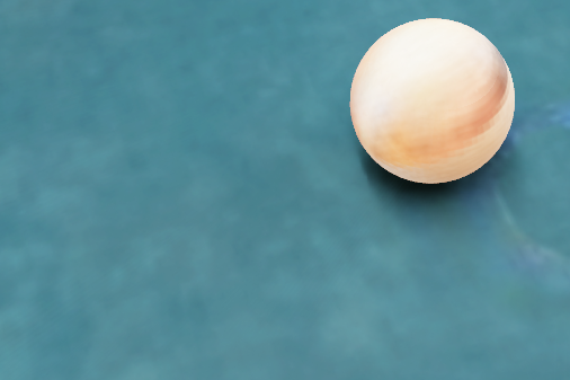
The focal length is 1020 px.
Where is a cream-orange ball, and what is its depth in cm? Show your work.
Location: (400, 103)
Endpoints: (350, 101), (514, 101)
Apparent size = 514 - 350 = 164 px
Actual size: about 6.2 cm
Distance = focal length * actual size / apparent size = 1020 * 6.2 / 164 = 38.6 cm
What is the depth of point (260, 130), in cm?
43.9
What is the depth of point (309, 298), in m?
0.394
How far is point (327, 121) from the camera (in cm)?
44.0
